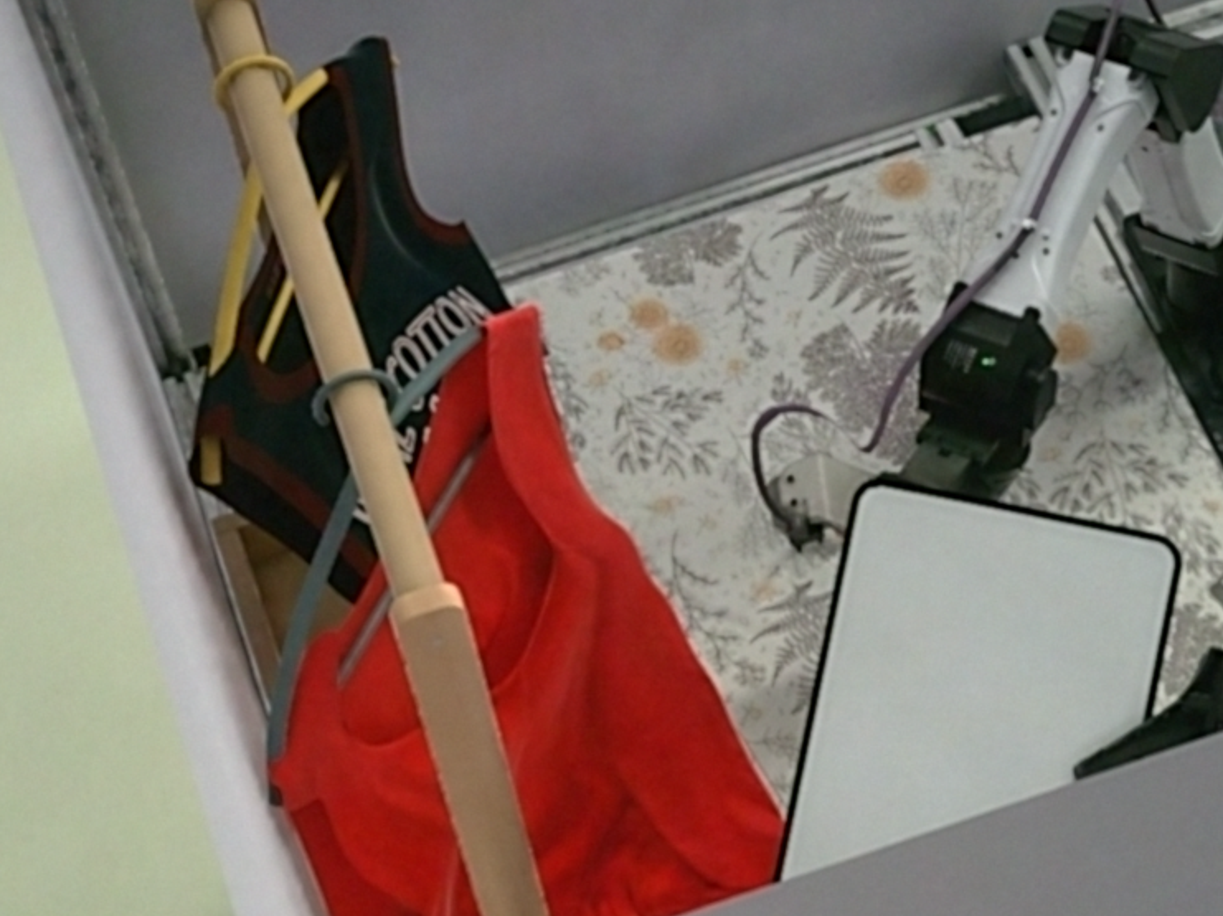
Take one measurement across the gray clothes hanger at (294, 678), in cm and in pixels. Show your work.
Physical span ≈ 19.0 cm
Edges: (267, 790), (344, 482)
Span in the image = √((344 - 267)² + (790 - 482)²) = 317 px
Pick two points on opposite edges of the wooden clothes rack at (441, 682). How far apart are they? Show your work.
Physical span ≈ 4.0 cm
Edges: (411, 683), (480, 662)
Span in the image = √((480 - 411)² + (683 - 662)²) = 72 px
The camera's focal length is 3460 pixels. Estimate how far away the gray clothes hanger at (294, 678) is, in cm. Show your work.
Depth = focal length × physical span / span in the image = 3460 × 19.0 / 317 = 207.4 cm
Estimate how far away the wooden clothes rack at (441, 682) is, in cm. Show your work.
Depth = focal length × physical span / span in the image = 3460 × 4.0 / 72 = 192.2 cm
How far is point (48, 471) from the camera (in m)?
3.722
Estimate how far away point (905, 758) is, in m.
2.176
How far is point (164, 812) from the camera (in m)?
3.473
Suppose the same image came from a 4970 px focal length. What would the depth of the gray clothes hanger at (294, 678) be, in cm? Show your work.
Depth = focal length × physical span / span in the image = 4970 × 19.0 / 317 = 297.9 cm
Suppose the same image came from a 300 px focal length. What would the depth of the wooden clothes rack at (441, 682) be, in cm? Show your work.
Depth = focal length × physical span / span in the image = 300 × 4.0 / 72 = 16.7 cm
